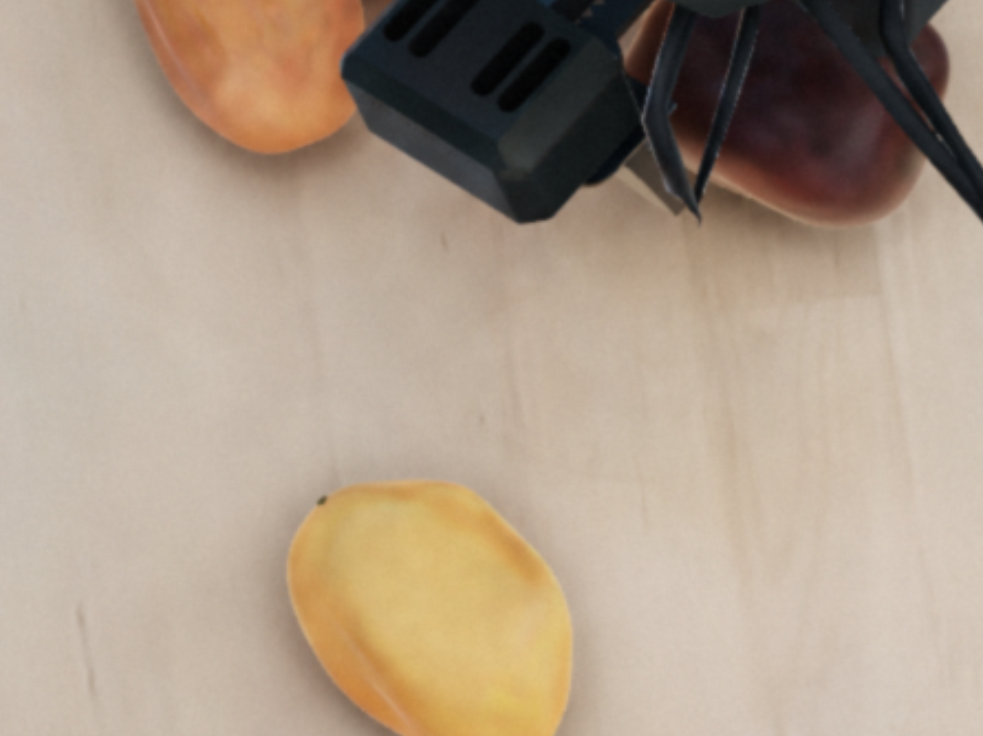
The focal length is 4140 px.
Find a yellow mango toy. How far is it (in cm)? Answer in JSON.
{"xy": [380, 620], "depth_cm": 96.1}
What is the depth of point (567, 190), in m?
0.91
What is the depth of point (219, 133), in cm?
101.6
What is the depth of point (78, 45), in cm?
103.7
